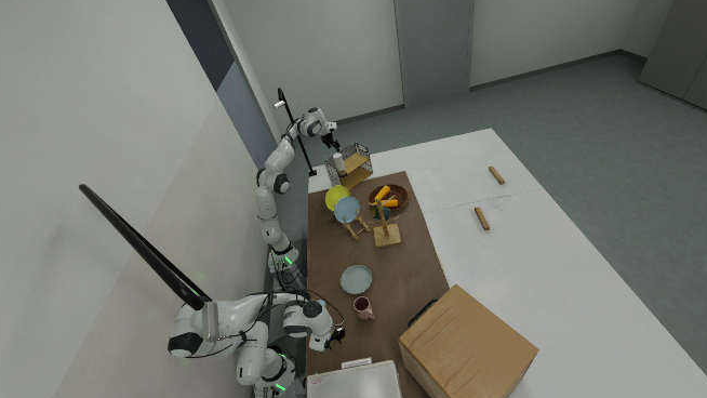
From the lens, the wooden cup rack at pixel (384, 234) is about 1.9 m away.
The distance between the lens and the grey plate at pixel (354, 281) is 1.7 m.
Ranking the brown box at pixel (471, 365) and point (647, 339) by depth, the farther comes out as point (647, 339).
Point (302, 231) is at a depth of 3.1 m.
